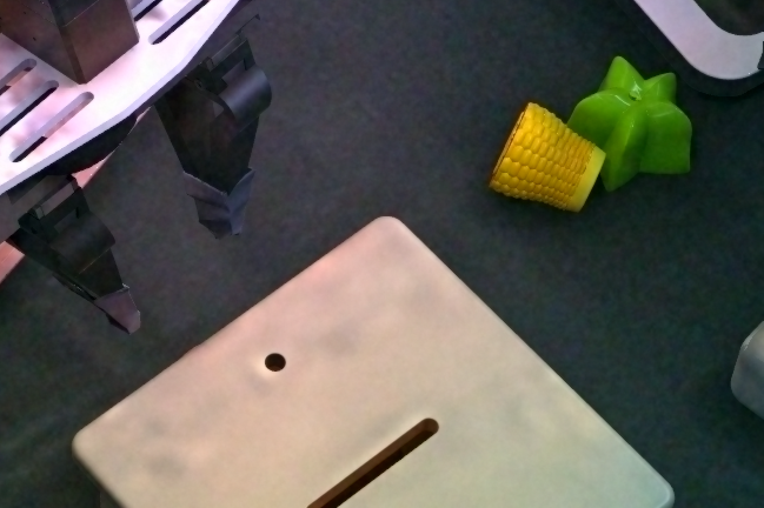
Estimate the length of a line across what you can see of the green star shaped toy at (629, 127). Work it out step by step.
Real span: about 4.5 cm
Opposite edges: (609, 66), (644, 172)
Apparent span = sqrt((644 - 609)^2 + (172 - 66)^2) = 112 px
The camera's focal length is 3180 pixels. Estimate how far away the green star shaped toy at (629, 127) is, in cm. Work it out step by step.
Distance = focal length * real span / apparent span = 3180 * 4.5 / 112 = 127.8 cm
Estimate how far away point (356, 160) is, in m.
1.290
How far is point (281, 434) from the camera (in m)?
1.098
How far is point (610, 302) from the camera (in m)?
1.254
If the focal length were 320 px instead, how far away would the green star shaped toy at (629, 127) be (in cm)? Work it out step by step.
Distance = focal length * real span / apparent span = 320 * 4.5 / 112 = 12.9 cm
